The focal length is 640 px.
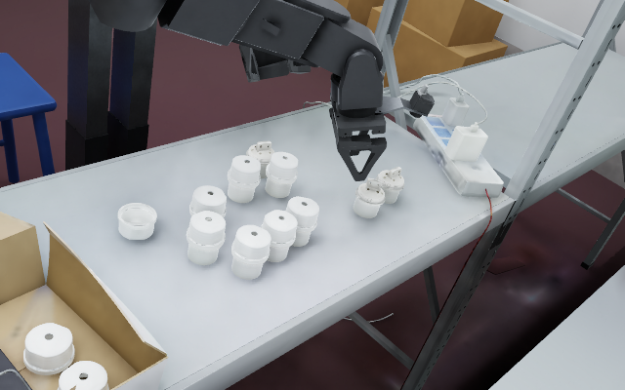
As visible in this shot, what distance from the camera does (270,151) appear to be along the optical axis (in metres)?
1.026

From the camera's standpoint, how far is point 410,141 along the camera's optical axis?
1.257 m

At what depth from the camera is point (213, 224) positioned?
819mm

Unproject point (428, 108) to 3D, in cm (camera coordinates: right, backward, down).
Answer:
(15.9, -87.4, -11.9)

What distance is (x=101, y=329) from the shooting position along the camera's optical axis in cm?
71.2

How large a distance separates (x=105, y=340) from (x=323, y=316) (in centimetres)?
28.0

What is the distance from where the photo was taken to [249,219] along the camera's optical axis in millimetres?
947

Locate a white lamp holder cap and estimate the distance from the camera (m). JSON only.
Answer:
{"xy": [212, 232], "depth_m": 0.812}

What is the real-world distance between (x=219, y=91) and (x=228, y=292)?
6.867 feet

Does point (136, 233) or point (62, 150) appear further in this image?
point (62, 150)

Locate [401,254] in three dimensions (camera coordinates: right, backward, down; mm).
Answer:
(135, -963, 91)

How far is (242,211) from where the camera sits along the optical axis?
96.0 cm

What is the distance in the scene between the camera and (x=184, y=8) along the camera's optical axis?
2.146ft

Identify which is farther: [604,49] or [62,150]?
[62,150]

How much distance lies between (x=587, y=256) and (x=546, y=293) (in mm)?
281

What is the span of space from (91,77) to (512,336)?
1.452m

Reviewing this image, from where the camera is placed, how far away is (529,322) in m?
2.041

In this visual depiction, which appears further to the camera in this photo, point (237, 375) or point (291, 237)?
point (291, 237)
